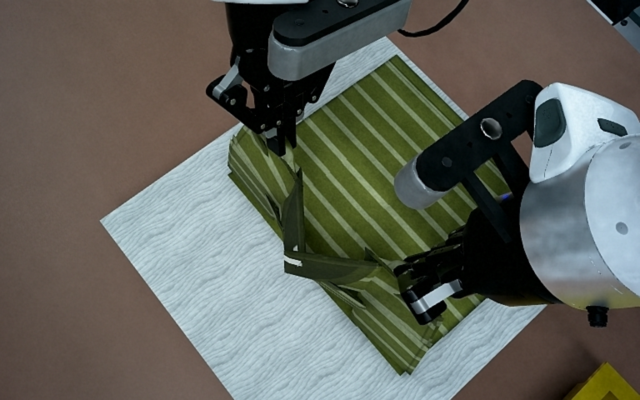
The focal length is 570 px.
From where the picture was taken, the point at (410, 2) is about 0.402 metres away.
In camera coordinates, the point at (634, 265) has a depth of 0.263 metres.
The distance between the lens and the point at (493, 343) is 0.618 metres.
